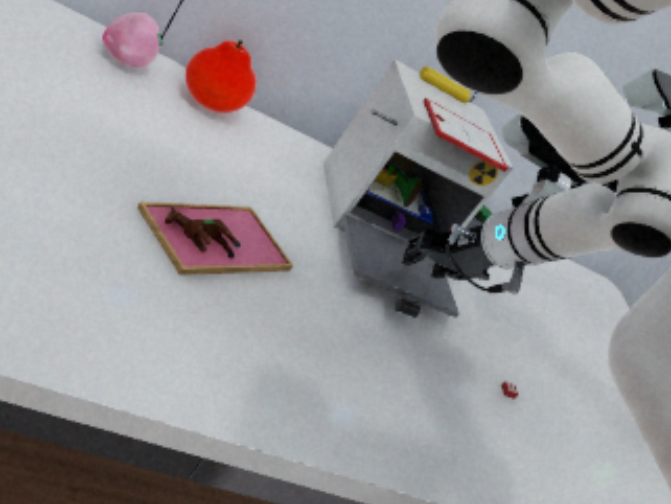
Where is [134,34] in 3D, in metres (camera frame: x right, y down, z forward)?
(-0.228, -0.249, 0.982)

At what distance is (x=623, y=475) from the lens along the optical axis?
942 millimetres

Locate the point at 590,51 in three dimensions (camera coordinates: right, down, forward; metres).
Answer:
(0.357, -0.282, 1.146)

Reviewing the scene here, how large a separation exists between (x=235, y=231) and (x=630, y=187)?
412mm

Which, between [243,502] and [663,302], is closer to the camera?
[663,302]

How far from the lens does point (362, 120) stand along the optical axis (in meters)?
1.052

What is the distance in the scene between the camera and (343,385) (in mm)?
787

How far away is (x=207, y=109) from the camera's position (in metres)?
1.053

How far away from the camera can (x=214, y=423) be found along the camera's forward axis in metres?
0.665

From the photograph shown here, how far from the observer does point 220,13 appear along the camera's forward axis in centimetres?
107.8

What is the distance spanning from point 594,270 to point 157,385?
3.047 ft

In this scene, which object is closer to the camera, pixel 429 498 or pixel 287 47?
pixel 429 498

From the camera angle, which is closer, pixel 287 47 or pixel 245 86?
pixel 245 86

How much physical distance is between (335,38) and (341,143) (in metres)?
0.143

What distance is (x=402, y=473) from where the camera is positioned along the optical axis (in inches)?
29.09

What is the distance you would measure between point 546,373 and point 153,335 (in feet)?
1.725

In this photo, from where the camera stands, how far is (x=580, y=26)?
44.20 inches
